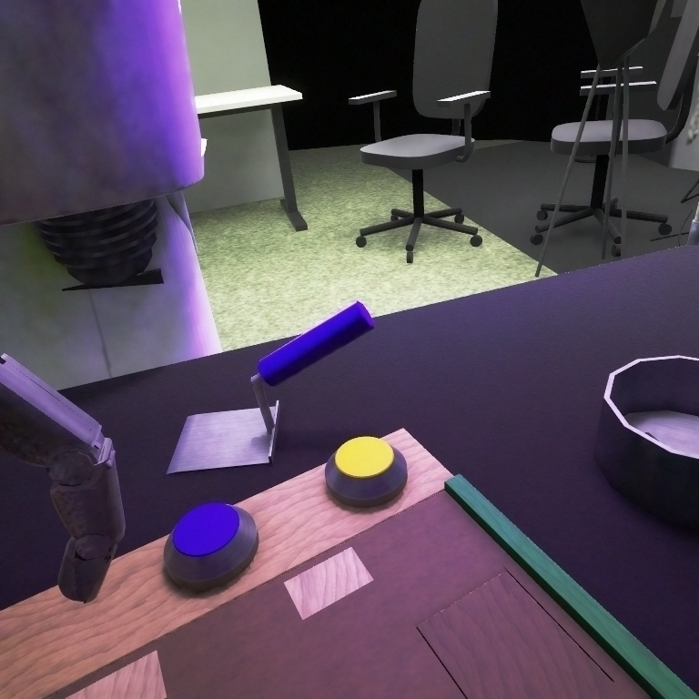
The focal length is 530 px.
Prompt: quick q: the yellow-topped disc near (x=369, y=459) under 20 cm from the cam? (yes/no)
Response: no

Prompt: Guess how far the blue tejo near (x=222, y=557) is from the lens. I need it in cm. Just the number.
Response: 23.6

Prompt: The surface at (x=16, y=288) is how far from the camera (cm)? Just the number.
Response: 53.6

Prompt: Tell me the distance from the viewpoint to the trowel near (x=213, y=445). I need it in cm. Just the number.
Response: 37.2

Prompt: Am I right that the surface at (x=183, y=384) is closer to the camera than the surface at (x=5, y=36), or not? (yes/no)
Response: no

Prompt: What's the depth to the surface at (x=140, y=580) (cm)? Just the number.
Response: 24.5

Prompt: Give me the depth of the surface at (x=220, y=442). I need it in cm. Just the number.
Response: 37.4

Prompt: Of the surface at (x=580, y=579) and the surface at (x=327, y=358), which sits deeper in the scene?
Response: surface at (x=327, y=358)

